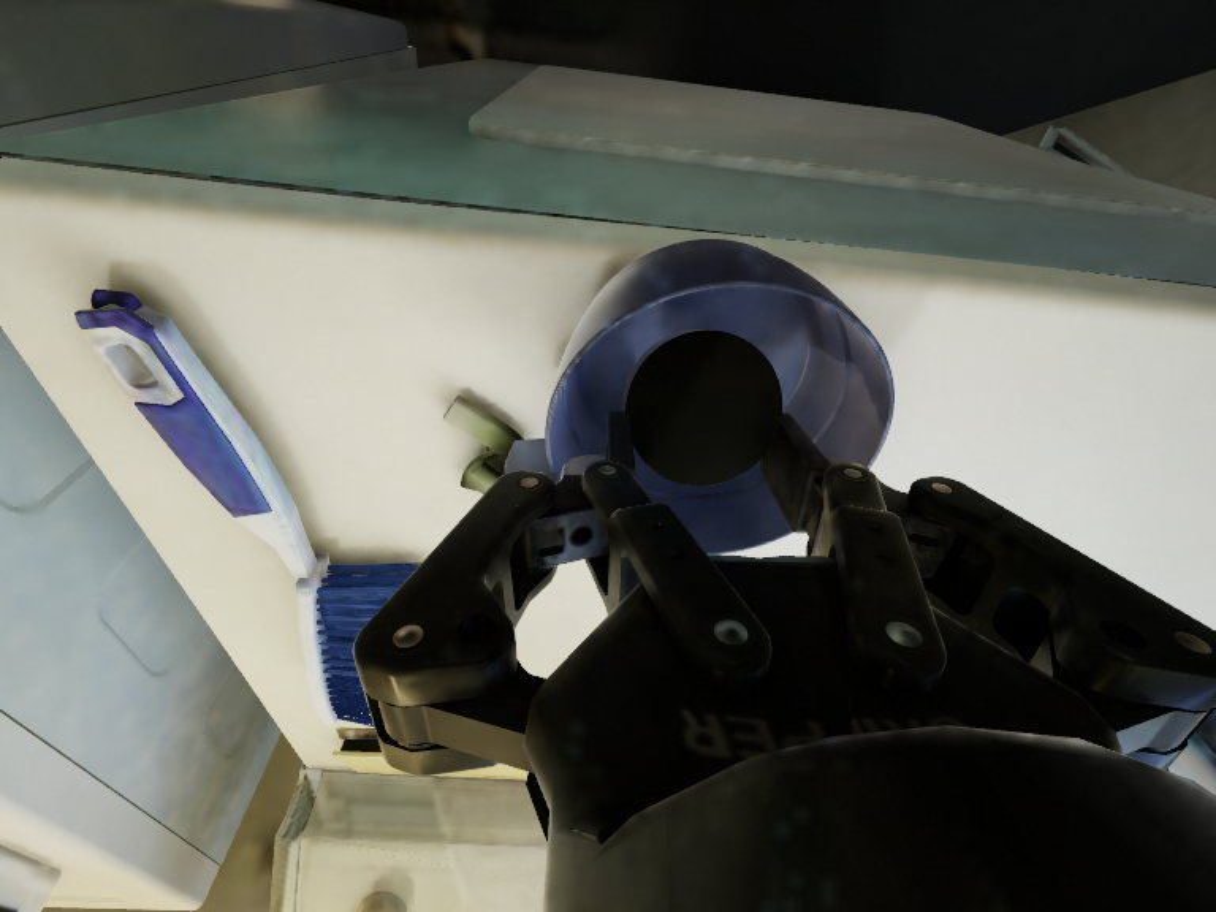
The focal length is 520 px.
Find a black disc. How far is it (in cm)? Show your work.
Position in the image: (711, 379)
Opposite edges: (702, 329), (702, 486)
Size in the image = 486 - 329 = 157 px
True size ~ 4.9 cm
Depth = focal length * true size / size in the image = 520 * 4.9 / 157 = 16.2 cm
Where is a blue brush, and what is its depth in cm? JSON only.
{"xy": [197, 407], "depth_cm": 19.6}
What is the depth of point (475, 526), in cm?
10.4
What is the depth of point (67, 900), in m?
0.493
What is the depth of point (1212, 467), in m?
0.236
